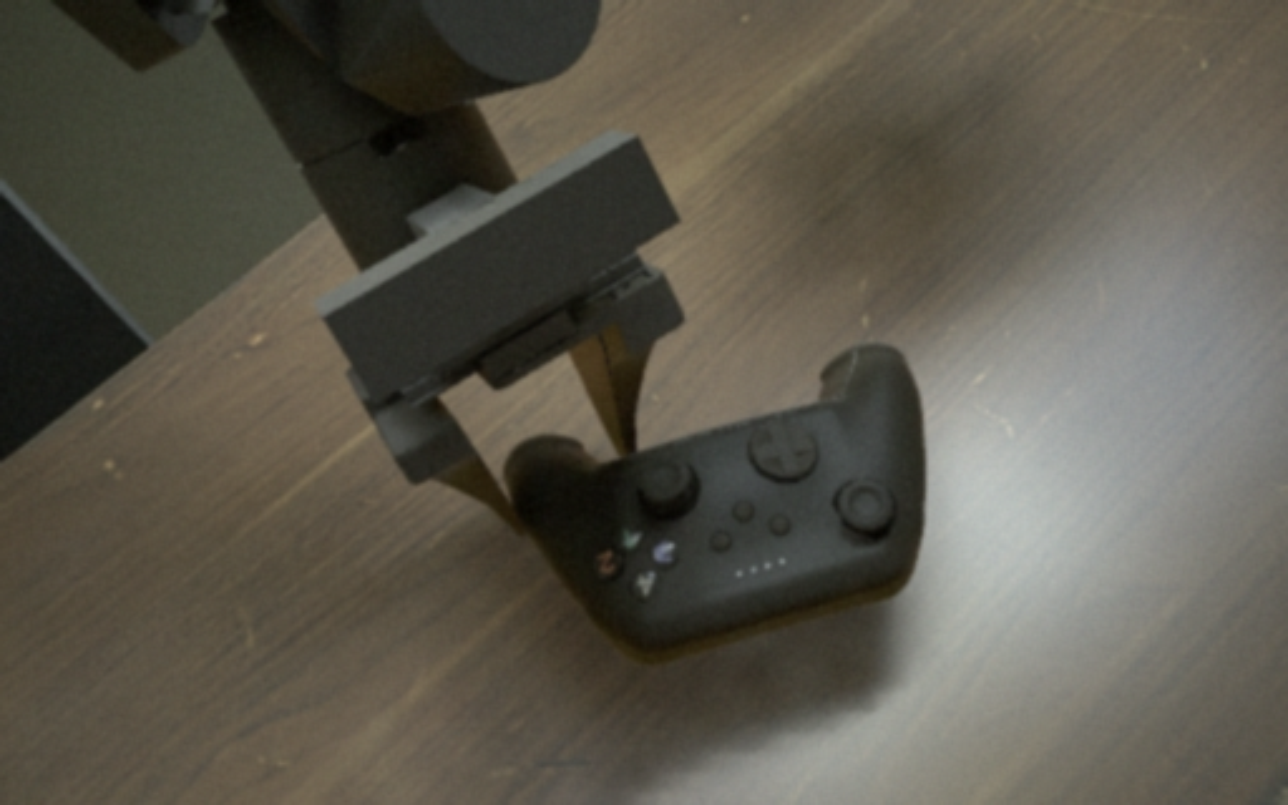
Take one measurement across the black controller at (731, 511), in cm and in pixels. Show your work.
Actual span ~ 13.8 cm
Endpoints: (546, 565), (925, 456)
Apparent span = sqrt((925 - 546)**2 + (565 - 456)**2) = 394 px
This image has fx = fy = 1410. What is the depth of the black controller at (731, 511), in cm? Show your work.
Depth = focal length * actual span / apparent span = 1410 * 13.8 / 394 = 49.4 cm
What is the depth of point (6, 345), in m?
0.885
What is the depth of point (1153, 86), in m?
0.625
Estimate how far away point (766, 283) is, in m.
0.610
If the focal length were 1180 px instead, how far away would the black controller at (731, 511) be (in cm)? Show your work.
Depth = focal length * actual span / apparent span = 1180 * 13.8 / 394 = 41.3 cm
